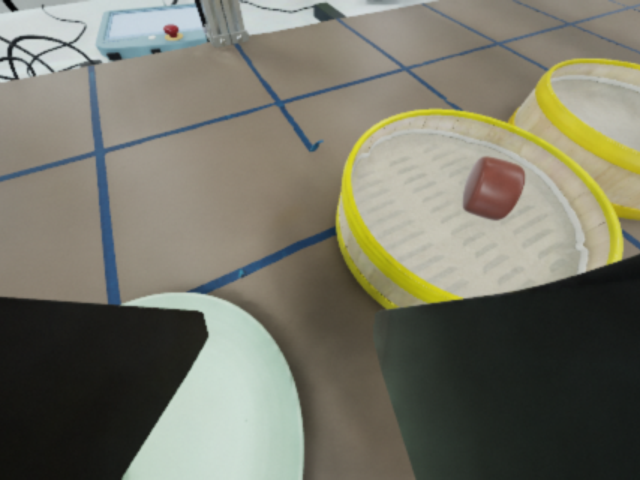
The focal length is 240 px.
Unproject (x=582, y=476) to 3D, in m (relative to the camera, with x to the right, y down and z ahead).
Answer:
(0.021, 0.019, 0.019)

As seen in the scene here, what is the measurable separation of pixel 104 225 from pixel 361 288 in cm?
27.3

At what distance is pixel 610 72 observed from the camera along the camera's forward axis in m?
0.324

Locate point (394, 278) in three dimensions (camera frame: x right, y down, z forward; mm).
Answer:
(53, 26, 165)

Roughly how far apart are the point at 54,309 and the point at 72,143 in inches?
16.35

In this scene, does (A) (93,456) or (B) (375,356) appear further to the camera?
(B) (375,356)

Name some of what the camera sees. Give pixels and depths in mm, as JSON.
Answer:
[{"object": "reddish-brown bun", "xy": [493, 179], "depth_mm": 204}]

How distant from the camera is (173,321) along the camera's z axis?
0.220 ft

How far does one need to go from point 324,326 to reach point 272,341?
51mm

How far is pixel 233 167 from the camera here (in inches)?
11.67

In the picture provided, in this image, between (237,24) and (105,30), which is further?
(105,30)

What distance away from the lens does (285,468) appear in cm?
14.5

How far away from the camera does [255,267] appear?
230mm

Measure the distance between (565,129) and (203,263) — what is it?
405 millimetres

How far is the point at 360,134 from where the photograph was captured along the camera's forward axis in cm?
33.1

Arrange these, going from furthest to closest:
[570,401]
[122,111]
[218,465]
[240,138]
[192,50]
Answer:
[192,50] → [122,111] → [240,138] → [218,465] → [570,401]

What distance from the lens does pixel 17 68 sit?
0.557 metres

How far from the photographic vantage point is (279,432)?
6.19 inches
